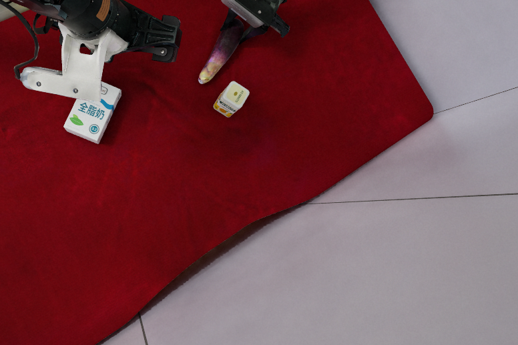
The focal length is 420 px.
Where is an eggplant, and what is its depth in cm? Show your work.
Position in the image: (213, 64)
Edge pixels: (207, 82), (238, 20)
Apparent size = sqrt((238 - 207)^2 + (82 - 20)^2) = 69 px
True size: about 14.7 cm
Distance = focal length * true size / apparent size = 420 * 14.7 / 69 = 89.5 cm
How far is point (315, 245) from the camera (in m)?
0.61
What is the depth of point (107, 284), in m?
0.77
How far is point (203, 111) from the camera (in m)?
0.85
